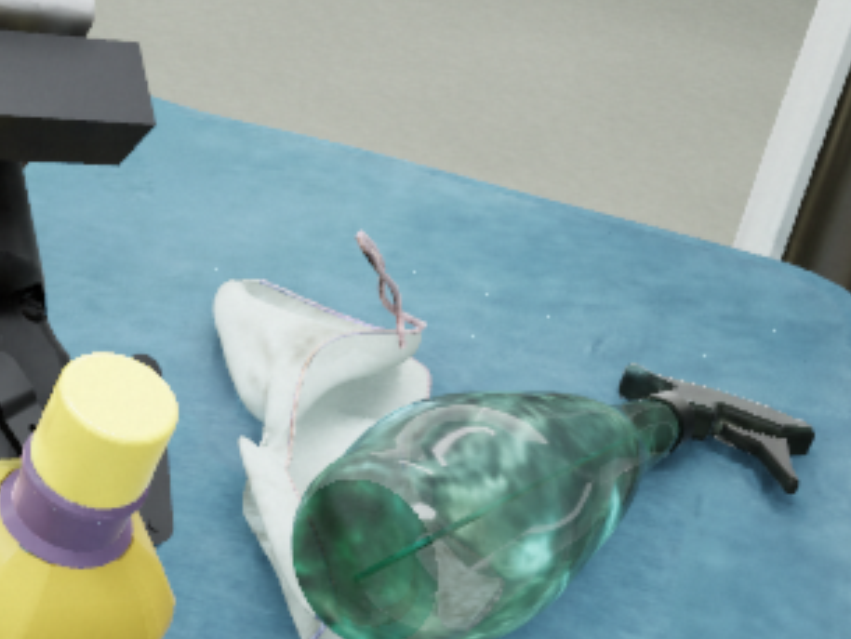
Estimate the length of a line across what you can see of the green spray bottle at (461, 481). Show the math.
Real span ≈ 9.2 cm
Opposite edges: (393, 413), (565, 585)
Span in pixels = √((565 - 393)² + (585 - 413)²) = 243 px
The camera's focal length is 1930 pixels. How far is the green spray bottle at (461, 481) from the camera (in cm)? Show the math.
Depth = focal length × real span / span in pixels = 1930 × 9.2 / 243 = 73.1 cm
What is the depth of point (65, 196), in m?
1.021
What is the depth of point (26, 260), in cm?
54.4
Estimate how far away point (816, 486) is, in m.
0.914
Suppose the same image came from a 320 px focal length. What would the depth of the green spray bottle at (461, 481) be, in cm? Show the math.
Depth = focal length × real span / span in pixels = 320 × 9.2 / 243 = 12.1 cm
